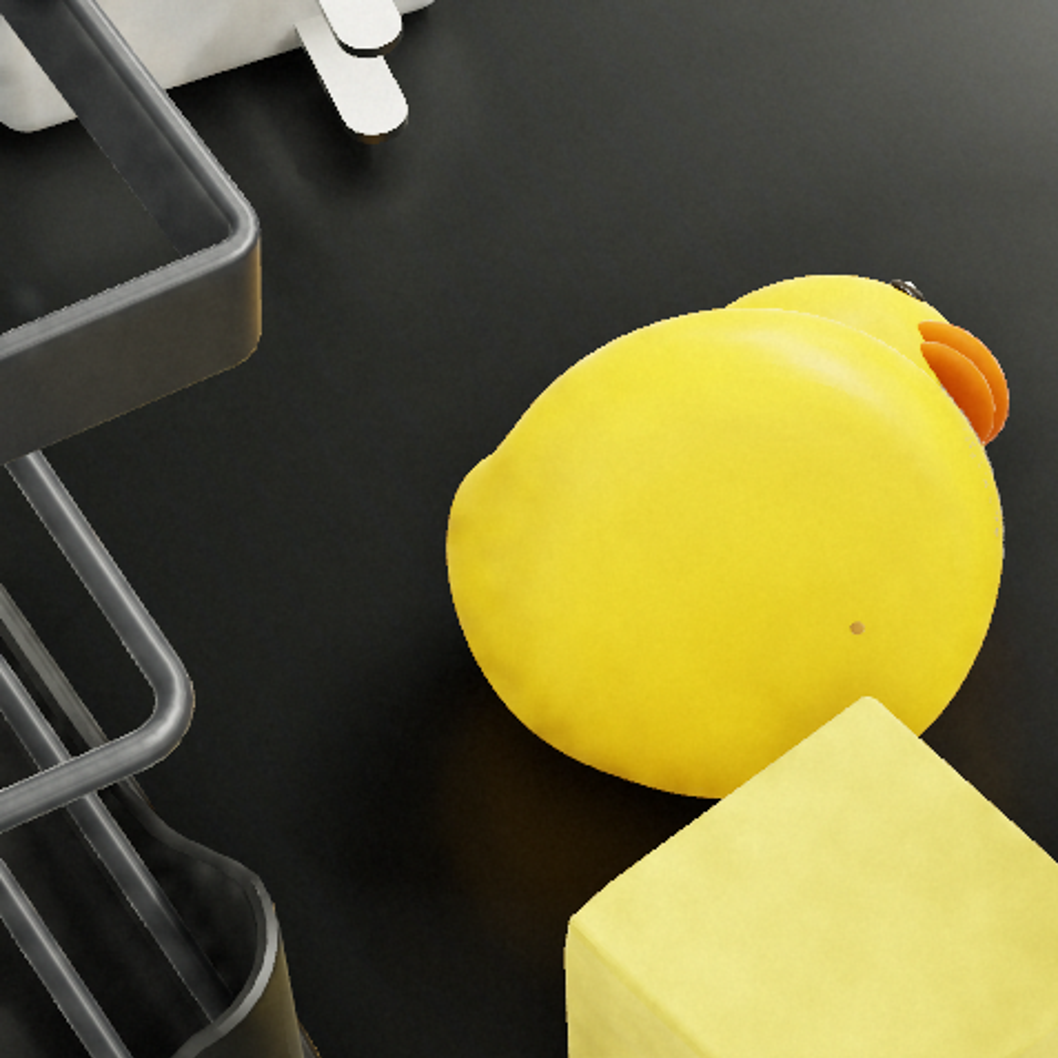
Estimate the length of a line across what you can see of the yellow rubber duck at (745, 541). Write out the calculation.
Physical size ~ 4.9 cm
Endpoints: (463, 631), (991, 463)
Size in pixels = sqrt((991 - 463)**2 + (631 - 463)**2) = 554 px
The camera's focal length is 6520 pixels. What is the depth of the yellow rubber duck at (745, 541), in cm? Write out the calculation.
Distance from the camera = focal length * physical size / size in pixels = 6520 * 4.9 / 554 = 57.7 cm
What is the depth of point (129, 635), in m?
0.512
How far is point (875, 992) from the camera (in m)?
0.537
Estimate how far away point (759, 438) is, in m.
0.566
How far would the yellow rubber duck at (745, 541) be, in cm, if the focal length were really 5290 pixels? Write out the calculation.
Distance from the camera = focal length * physical size / size in pixels = 5290 * 4.9 / 554 = 46.8 cm
